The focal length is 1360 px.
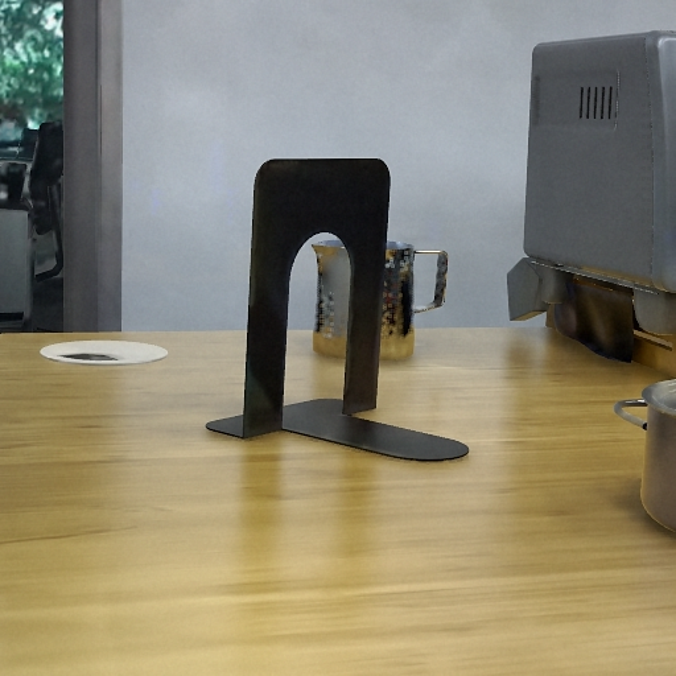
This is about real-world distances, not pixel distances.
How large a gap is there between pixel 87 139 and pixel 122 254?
0.370 ft

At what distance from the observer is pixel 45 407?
0.81 metres

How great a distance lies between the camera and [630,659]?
0.47 meters

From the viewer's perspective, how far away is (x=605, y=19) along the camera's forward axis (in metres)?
1.40

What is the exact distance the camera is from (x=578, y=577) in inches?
21.79

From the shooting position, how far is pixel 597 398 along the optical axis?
35.63 inches

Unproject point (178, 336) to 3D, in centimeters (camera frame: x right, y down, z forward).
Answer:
(-12.6, -0.2, 107.7)

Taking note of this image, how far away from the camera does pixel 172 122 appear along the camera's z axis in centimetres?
127.8

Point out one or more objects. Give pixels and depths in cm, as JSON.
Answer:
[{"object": "black bookend", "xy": [285, 218], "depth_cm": 75.0}]

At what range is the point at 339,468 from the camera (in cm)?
70.6

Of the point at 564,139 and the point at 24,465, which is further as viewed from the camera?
the point at 564,139

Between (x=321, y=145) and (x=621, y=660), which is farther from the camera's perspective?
(x=321, y=145)

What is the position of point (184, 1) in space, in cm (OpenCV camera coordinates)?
(-14.3, -31.3, 126.6)

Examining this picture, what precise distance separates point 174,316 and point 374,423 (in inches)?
21.36

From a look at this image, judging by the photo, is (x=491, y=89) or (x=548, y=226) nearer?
(x=548, y=226)

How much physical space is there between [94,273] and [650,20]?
632 mm

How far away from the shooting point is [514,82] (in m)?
1.38

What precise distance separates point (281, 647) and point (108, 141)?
2.823ft
